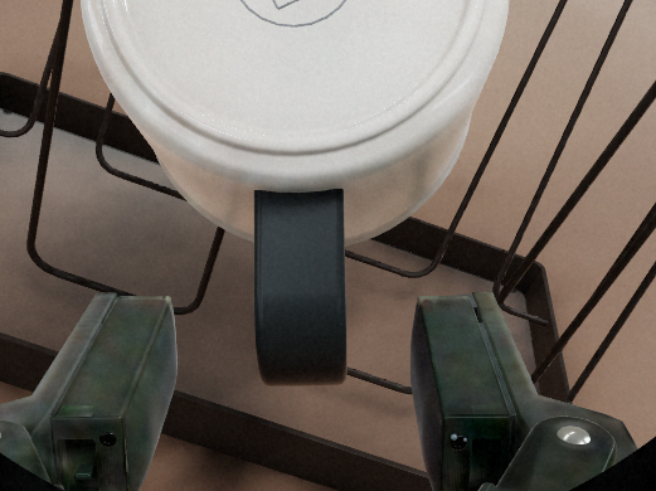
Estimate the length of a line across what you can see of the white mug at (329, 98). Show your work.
Real size ≈ 6.8 cm
Endpoints: (116, 98), (478, 98)
Size in pixels = 478 - 116 = 362 px
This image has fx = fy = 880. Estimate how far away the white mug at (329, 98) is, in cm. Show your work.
Depth = focal length × real size / size in pixels = 880 × 6.8 / 362 = 16.5 cm
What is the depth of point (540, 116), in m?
0.529
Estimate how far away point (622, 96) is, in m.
0.612
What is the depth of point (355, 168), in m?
0.162
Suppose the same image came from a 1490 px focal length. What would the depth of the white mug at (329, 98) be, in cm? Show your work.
Depth = focal length × real size / size in pixels = 1490 × 6.8 / 362 = 28.0 cm
